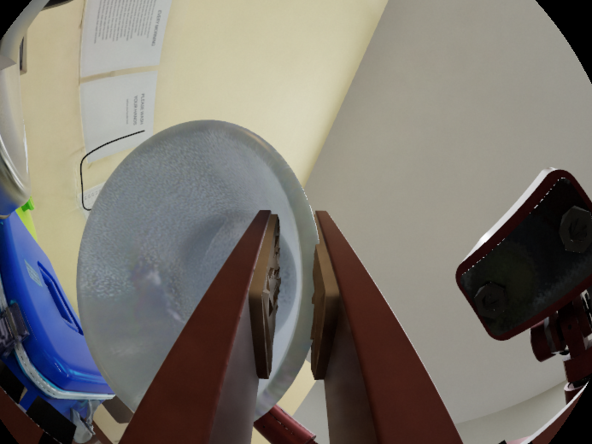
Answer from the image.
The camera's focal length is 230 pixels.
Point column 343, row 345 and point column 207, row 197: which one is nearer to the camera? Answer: point column 343, row 345
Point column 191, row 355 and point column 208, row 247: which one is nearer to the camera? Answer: point column 191, row 355
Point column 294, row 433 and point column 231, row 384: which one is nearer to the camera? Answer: point column 231, row 384
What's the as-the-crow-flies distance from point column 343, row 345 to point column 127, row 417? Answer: 161.1 cm
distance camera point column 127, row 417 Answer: 74.4 cm
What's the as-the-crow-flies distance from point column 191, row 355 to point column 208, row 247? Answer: 10.1 cm
